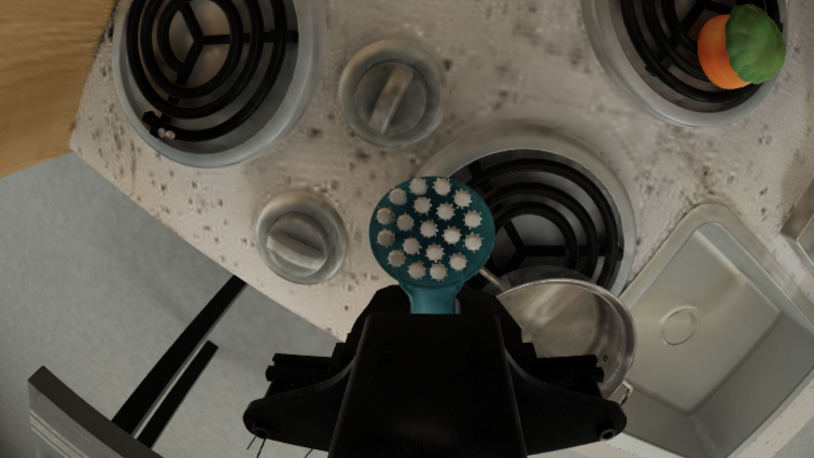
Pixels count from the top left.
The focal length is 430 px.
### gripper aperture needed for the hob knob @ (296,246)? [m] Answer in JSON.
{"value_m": 0.035}

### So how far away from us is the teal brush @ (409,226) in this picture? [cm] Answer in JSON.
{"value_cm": 12.7}

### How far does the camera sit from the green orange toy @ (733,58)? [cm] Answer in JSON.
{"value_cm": 14.9}

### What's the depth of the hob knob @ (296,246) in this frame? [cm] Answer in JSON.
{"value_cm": 21.7}

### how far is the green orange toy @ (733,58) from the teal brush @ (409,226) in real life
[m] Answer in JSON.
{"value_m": 0.153}

